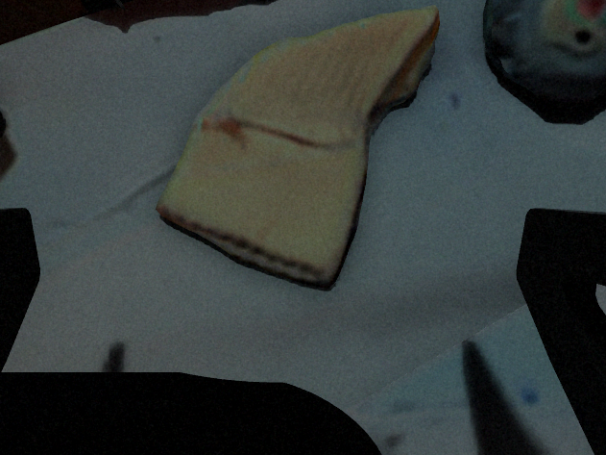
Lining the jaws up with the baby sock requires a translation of 3.5 inches to the right and 1.1 inches up.
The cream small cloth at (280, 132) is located 2.9 inches from the end effector's fingertips.
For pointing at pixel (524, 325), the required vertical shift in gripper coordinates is down.
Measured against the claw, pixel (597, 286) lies right.
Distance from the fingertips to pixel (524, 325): 3.6 inches.
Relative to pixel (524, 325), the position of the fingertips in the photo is higher.
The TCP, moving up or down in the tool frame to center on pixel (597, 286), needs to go 1.5 inches down.
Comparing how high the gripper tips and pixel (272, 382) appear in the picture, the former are higher.
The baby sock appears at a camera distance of 6.4 inches.
